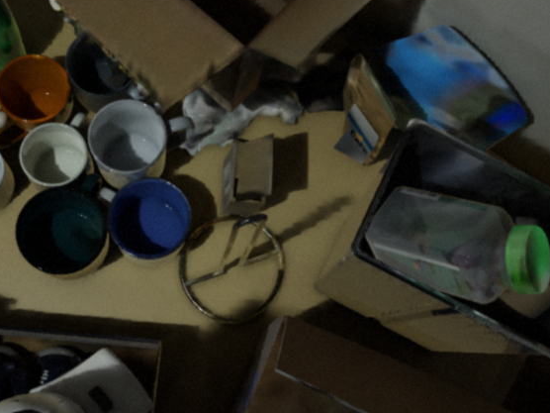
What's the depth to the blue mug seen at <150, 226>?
Roughly 110.6 cm
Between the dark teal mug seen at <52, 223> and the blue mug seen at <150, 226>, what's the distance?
Roughly 12.2 cm
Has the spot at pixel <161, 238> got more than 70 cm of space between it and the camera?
Yes
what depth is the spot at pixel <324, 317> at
Roughly 111.4 cm
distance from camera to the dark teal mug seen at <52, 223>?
Roughly 109.2 cm
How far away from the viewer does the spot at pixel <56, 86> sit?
Roughly 110.9 cm
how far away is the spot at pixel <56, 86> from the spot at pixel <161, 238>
Roughly 23.7 cm
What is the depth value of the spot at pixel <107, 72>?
Roughly 114.0 cm
